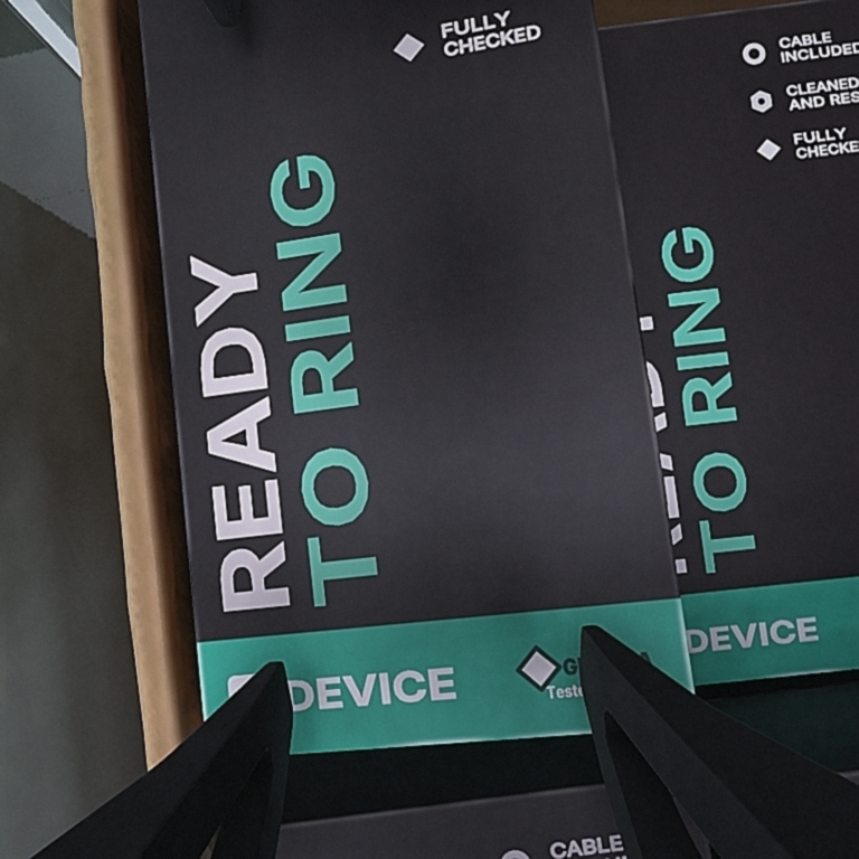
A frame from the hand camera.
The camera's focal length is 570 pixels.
how much do we translate the arm in the plane at right angles to the fingers to target the surface at (x=821, y=248)
=> 117 mm right; 72 mm up
How far is the surface at (x=821, y=248) from where the picture was taken?
=> 169 mm
Tell the distance of the fingers tips to the surface at (x=748, y=162).
=> 168 mm
Relative to the hand, does the surface at (x=738, y=318) fall on the left or right?
=> right
gripper pushed 200 mm where it points... still short of the surface at (x=738, y=318)? Return a boolean.
=> false
